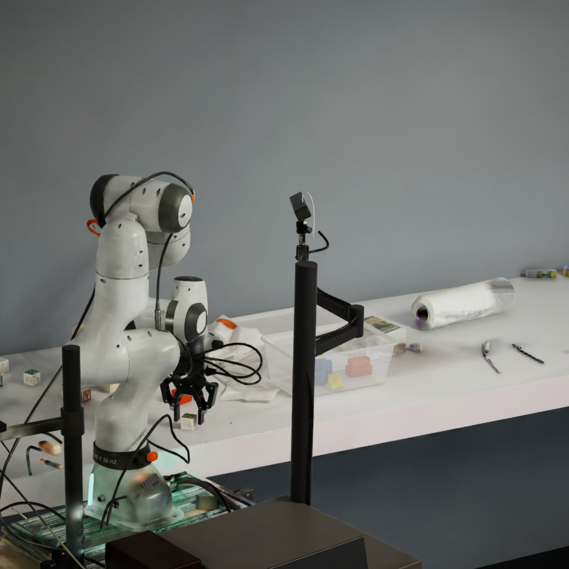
distance from camera to the paper towel roll @ column 488, row 297?
=> It's about 16.0 feet away.
Can you tell how much farther the camera is from pixel column 361, row 196 than from pixel column 417, row 407?
=> Just about 2.2 feet.
Say which is nearer to the lens: pixel column 180, row 288 or pixel column 374, row 516.
=> The closer one is pixel column 180, row 288.
Depth of pixel column 174, row 159 from the viewer?
=> About 15.2 feet.
Tell me: pixel column 503, row 400 or pixel column 567, row 96, which is nearer the camera?
=> The nearer one is pixel column 503, row 400.
what is distance between pixel column 567, row 96 and the paper towel roll @ column 488, row 297
=> Looks like 2.4 feet.
